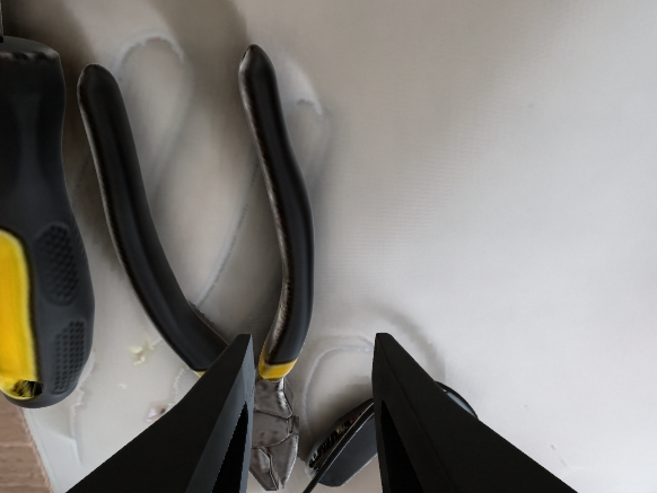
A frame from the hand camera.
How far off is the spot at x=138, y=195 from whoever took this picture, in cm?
It's 12.1 cm away.

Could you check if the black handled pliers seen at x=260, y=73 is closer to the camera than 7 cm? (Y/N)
N

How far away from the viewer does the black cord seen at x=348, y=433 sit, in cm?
16.6 cm from the camera.

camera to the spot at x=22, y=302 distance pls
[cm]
11.7 cm.

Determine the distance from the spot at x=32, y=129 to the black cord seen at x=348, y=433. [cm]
12.5 cm or so.

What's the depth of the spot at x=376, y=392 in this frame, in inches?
4.4 in.

